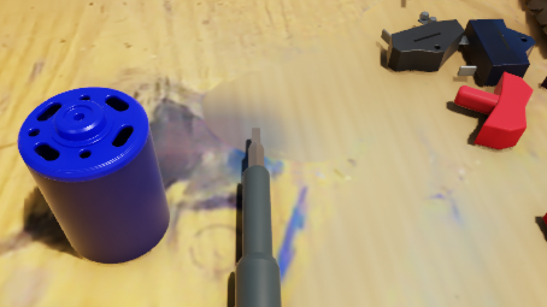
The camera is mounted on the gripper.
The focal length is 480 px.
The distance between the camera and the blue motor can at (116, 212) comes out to 10.1 cm.
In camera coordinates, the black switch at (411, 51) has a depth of 16.5 cm.
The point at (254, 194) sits 12.0 cm from the camera.
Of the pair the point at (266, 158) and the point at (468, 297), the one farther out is the point at (266, 158).
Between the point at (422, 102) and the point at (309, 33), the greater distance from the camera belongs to the point at (309, 33).
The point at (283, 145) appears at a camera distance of 14.5 cm.
